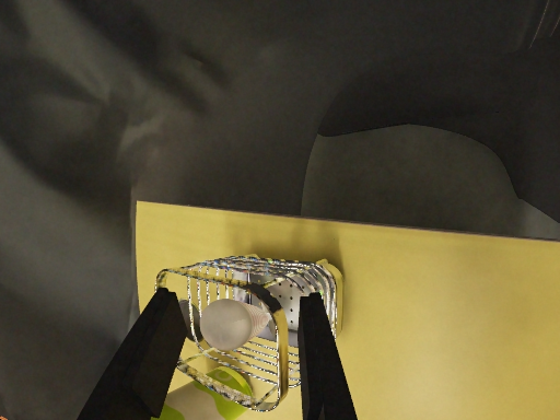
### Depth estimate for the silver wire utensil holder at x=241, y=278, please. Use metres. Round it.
0.23 m

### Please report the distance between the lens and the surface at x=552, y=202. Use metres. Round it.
0.51 m

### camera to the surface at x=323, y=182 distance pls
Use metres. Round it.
0.99 m

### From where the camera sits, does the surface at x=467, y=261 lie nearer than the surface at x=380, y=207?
yes

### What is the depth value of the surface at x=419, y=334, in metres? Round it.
0.16 m

